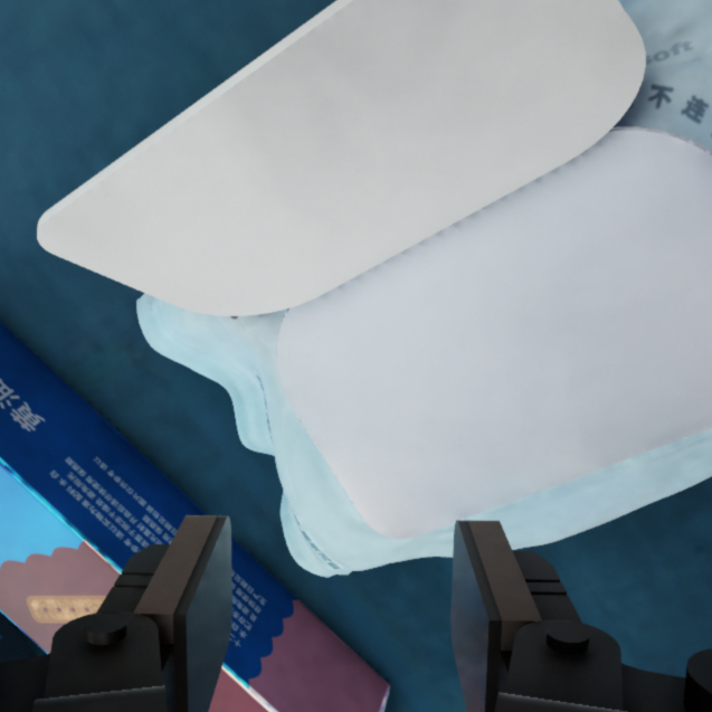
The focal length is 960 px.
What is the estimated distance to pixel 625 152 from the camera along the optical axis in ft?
0.638

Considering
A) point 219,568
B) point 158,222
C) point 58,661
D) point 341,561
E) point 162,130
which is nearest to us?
point 58,661

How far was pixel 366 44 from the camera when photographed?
6.20 inches

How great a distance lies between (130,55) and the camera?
0.288m

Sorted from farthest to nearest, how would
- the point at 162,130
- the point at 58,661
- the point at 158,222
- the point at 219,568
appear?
the point at 158,222, the point at 162,130, the point at 219,568, the point at 58,661

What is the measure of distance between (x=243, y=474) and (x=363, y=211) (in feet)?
0.523

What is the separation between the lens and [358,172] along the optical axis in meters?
0.188

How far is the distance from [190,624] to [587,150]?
12.6 cm

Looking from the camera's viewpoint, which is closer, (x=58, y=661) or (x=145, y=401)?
(x=58, y=661)

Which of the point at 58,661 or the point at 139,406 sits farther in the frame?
the point at 139,406

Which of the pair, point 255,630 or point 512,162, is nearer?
point 512,162

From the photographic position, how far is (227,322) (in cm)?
24.6

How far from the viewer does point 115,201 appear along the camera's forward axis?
18.3 cm

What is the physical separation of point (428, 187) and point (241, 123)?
0.146ft

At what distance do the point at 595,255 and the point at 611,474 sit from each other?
0.056m

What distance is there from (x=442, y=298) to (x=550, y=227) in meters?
0.030

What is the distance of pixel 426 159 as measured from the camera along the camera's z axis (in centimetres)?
18.8

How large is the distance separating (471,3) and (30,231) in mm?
212

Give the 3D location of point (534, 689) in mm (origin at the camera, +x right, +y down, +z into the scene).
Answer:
(19, 35, 102)

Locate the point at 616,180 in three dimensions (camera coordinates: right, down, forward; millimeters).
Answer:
(53, -36, 197)

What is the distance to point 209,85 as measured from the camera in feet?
0.934

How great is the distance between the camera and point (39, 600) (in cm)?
32.0

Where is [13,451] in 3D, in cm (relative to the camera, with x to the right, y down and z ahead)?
(-10.9, 3.0, 30.7)
